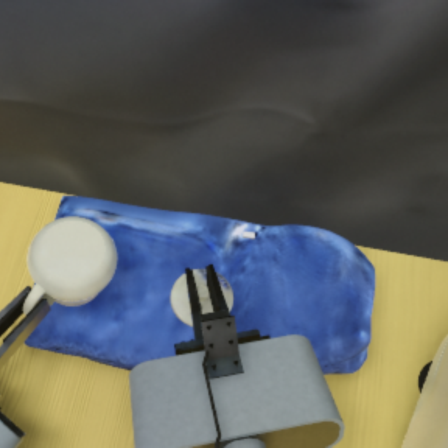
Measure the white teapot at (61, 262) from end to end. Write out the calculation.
Actual span ≈ 8.3 cm
Edge pixels: (28, 269), (116, 253)
Span in pixels = √((116 - 28)² + (269 - 253)²) = 89 px
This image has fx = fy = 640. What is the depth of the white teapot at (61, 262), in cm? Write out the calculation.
Distance from the camera = focal length · actual span / span in pixels = 640 · 8.3 / 89 = 59.7 cm
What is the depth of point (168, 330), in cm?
68.4
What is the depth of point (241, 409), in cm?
48.5
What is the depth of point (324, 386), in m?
0.502
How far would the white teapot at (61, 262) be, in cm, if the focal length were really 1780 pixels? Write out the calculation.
Distance from the camera = focal length · actual span / span in pixels = 1780 · 8.3 / 89 = 166.0 cm
